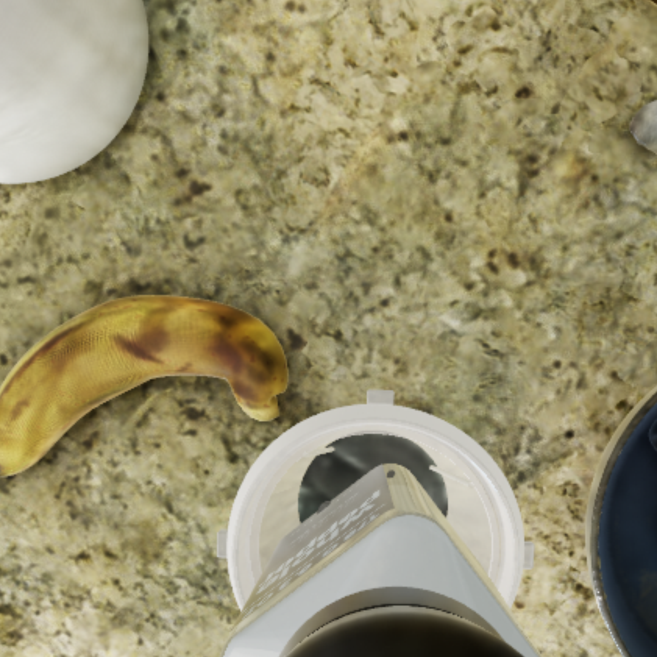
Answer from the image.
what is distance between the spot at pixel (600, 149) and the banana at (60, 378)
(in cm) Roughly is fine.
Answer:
Roughly 29 cm.
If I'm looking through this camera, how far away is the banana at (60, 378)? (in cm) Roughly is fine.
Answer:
Roughly 41 cm.
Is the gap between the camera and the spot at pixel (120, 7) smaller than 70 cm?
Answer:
Yep.
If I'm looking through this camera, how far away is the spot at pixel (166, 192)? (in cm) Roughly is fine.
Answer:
Roughly 45 cm.
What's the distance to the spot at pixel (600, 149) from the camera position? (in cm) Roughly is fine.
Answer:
Roughly 44 cm.
